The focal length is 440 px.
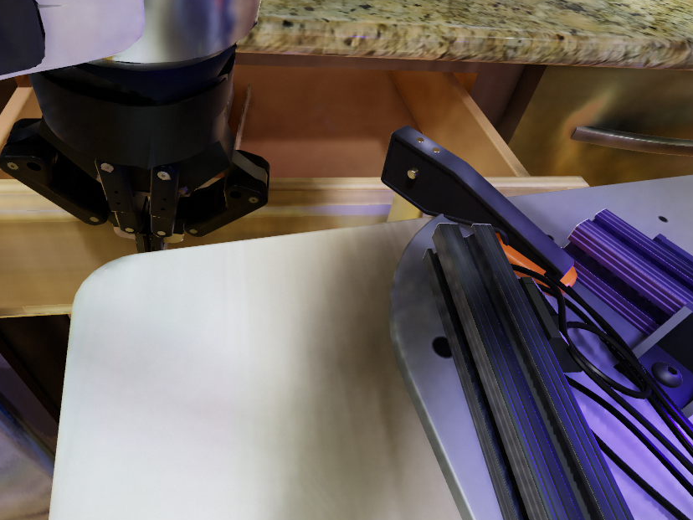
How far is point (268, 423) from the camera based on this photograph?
15.3cm

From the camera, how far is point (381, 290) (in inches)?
7.82

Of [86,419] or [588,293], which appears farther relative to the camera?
[588,293]

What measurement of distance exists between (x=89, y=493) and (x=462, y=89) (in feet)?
1.570

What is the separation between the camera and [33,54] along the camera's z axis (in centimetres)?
9.9

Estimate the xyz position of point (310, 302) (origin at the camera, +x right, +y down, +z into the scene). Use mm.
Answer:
(-16, 18, 188)

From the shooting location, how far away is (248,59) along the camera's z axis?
410mm

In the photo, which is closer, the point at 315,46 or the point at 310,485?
the point at 310,485

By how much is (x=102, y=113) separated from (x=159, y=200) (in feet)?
0.251

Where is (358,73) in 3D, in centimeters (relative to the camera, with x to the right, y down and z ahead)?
(1.7, -28.4, 65.6)

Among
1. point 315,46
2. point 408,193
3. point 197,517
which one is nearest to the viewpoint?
point 197,517

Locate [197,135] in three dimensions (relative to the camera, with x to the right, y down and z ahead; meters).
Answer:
(-0.059, -0.049, 0.167)

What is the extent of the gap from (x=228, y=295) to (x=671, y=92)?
21.90 inches

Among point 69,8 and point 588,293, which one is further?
point 588,293

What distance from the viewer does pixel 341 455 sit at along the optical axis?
15.0 cm

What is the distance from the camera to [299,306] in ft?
0.611

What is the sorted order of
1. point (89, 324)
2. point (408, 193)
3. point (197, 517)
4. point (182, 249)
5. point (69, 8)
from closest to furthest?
1. point (69, 8)
2. point (197, 517)
3. point (89, 324)
4. point (182, 249)
5. point (408, 193)

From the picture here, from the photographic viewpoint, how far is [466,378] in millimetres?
160

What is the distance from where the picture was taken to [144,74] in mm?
136

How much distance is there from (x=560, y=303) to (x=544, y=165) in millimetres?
436

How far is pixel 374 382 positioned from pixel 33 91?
1.317ft

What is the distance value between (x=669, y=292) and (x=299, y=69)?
22.88 inches

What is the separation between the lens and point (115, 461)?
0.137 meters
